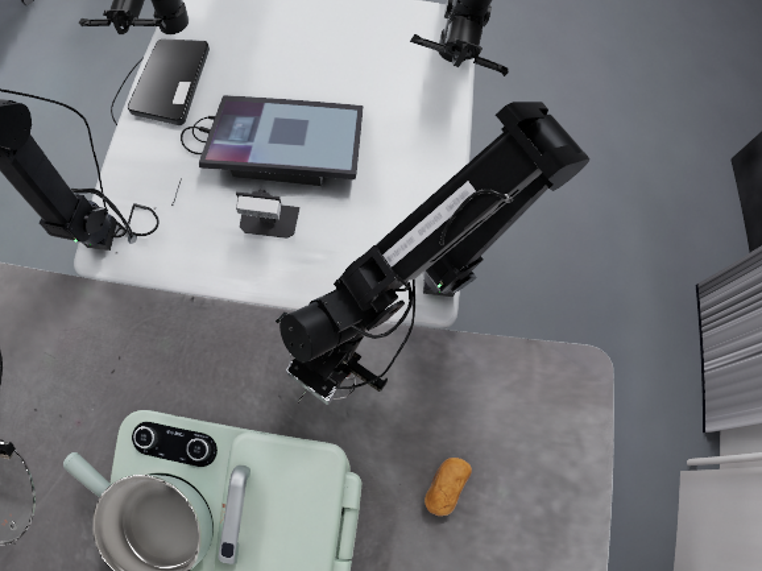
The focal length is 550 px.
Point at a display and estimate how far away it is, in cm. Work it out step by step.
Position in the image: (334, 140)
Edge pixels: (209, 132), (359, 147)
Span in the image = √((359 - 209)² + (147 - 132)²) = 151 px
True span ≈ 27.3 cm
Distance = focal length × true span / span in the image = 550 × 27.3 / 151 = 99.4 cm
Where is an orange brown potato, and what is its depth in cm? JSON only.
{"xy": [448, 492], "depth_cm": 75.8}
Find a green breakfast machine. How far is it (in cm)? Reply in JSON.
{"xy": [295, 509], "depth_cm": 69.8}
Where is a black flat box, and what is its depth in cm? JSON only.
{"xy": [161, 83], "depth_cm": 99.0}
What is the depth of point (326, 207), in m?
0.951
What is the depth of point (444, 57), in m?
1.063
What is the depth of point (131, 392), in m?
0.822
